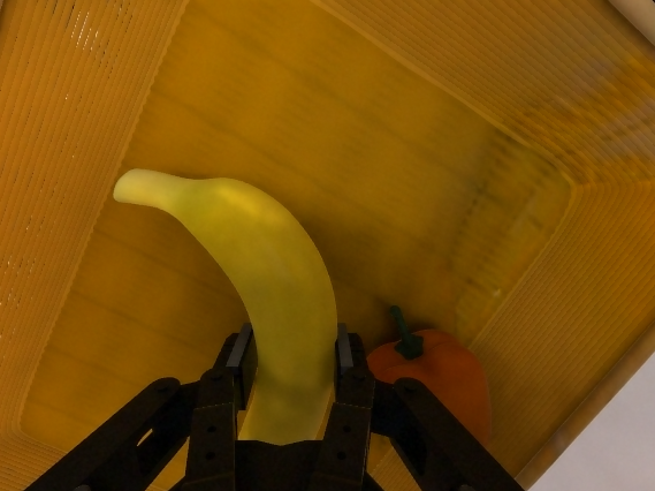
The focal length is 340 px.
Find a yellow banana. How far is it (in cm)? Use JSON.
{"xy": [266, 248], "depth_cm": 12.8}
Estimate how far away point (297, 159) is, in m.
0.197
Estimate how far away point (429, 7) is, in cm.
15.9
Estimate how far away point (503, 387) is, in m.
0.212
